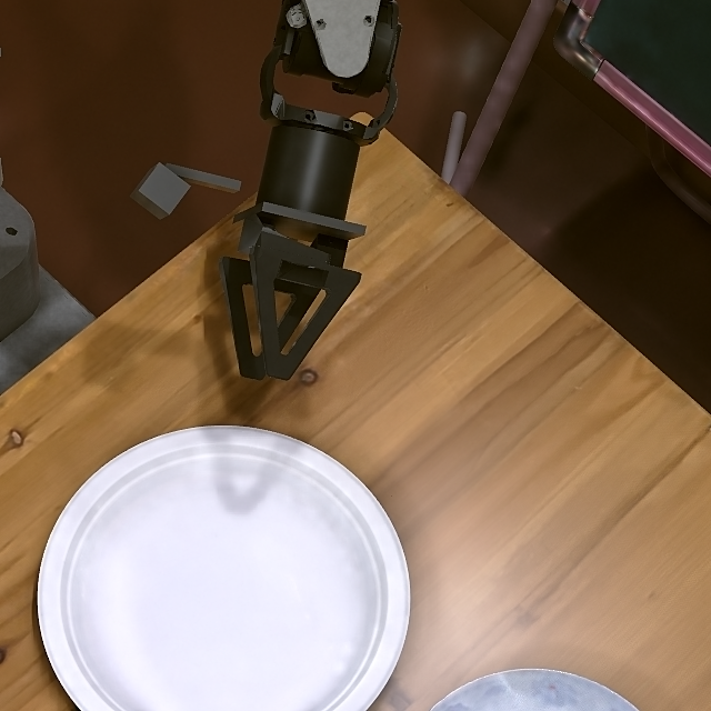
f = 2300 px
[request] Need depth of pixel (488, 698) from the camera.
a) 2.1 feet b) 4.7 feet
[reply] b)
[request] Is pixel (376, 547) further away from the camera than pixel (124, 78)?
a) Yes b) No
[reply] b)
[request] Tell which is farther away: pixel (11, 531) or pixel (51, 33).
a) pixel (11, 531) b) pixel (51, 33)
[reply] b)
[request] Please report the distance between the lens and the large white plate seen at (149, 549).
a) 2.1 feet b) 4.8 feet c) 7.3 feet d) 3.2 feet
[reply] b)
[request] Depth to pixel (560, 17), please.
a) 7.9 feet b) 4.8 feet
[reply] a)
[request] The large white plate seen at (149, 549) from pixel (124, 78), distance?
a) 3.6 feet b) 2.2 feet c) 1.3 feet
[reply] a)
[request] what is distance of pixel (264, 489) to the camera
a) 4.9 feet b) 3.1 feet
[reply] a)
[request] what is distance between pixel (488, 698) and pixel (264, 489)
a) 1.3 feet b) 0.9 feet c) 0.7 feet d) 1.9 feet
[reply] c)
